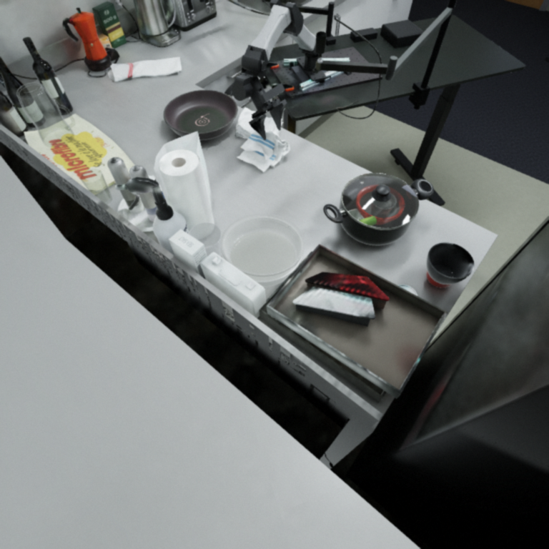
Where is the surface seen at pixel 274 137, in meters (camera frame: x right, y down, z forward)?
(0.001, -0.520, 1.386)

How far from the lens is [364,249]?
1206mm

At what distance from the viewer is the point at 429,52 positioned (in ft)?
6.003

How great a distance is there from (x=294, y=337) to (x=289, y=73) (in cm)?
132.4

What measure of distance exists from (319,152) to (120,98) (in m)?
0.988

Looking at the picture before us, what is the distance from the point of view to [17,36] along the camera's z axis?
1.664 meters

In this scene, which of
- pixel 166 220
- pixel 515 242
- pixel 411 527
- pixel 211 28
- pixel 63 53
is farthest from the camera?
pixel 515 242

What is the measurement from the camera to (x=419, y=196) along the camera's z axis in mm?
1199

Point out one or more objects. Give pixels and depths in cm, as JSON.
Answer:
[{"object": "large clear glass", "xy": [46, 105], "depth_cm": 138.0}, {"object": "crumpled white towel", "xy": [264, 151], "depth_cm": 144.2}, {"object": "tray", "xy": [389, 345], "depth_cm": 95.7}, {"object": "green coffee package", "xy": [115, 30], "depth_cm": 191.1}, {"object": "dark frying pan", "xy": [187, 115], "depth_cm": 161.3}]

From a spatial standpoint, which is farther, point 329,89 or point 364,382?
point 329,89

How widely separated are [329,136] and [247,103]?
3.468 feet

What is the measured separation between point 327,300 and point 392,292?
197 mm

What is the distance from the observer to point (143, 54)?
1.923 metres

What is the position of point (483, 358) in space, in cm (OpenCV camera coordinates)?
(40.4, 16.2, 70.5)

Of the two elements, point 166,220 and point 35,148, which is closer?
point 166,220

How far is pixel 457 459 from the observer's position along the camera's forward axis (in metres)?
0.686

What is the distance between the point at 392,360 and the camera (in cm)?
93.4

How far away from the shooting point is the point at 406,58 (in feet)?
3.819
